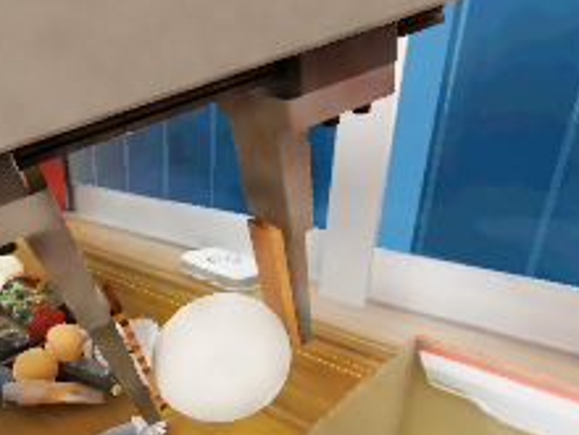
I'm wondering how far the white egg @ column 217, row 336 is from the point at column 140, row 75. (in cm)
Answer: 6.3
I'm wondering how far the point at column 277, row 299 is from the point at column 53, row 170. (in cm)
Answer: 72.4
I'm wondering how far the point at column 109, row 417 is from the point at column 322, row 112. (in cm)
Answer: 34.9
I'm wondering how far the point at column 151, row 199 is from the point at column 298, row 177. (in cm)
Answer: 55.5
